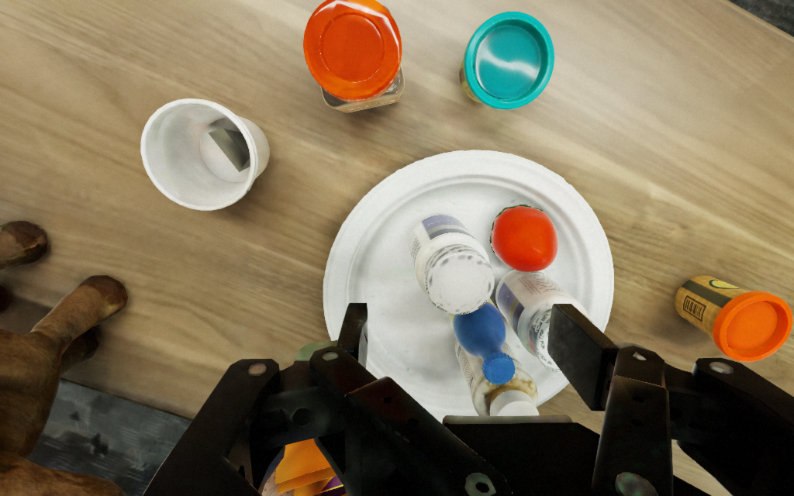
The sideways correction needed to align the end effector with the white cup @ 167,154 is 6.2 in to the left.
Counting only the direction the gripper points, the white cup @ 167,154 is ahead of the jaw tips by 4.1 in.
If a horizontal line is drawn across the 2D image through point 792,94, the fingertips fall below it.
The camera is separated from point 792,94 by 11.6 in.
